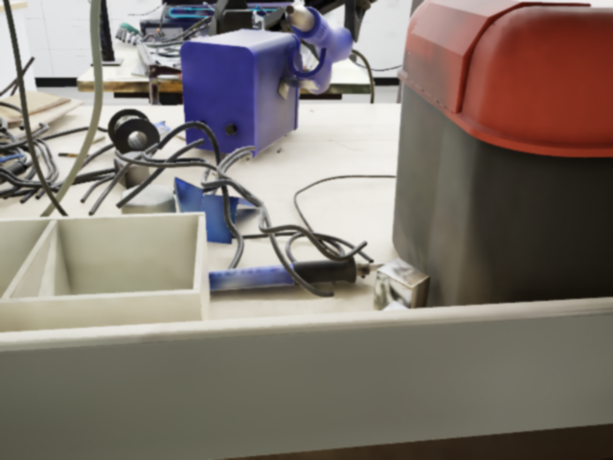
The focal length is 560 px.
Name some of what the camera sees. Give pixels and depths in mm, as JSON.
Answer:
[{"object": "blue soldering station", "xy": [225, 76], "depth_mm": 678}, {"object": "blue hot air gun", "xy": [327, 34], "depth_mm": 722}]

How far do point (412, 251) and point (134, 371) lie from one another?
24.7 centimetres

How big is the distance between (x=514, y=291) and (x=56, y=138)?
0.68 metres

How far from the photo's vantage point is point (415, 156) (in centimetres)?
41.8

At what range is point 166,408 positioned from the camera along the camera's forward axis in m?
0.27

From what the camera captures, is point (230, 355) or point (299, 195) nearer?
point (230, 355)

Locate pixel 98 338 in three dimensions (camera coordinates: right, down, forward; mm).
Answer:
(-94, 49, 255)

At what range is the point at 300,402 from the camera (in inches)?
11.03

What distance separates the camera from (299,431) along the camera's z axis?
0.948 feet

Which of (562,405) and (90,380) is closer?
(90,380)

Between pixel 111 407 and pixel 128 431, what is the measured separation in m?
0.02

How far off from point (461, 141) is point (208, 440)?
0.699ft

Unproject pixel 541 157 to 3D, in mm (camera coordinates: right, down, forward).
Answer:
(115, -35, 276)

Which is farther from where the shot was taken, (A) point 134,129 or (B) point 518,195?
(A) point 134,129

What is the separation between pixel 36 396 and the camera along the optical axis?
0.844 ft

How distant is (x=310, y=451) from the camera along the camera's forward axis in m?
0.34

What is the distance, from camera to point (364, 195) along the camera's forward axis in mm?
622

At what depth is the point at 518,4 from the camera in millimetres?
296
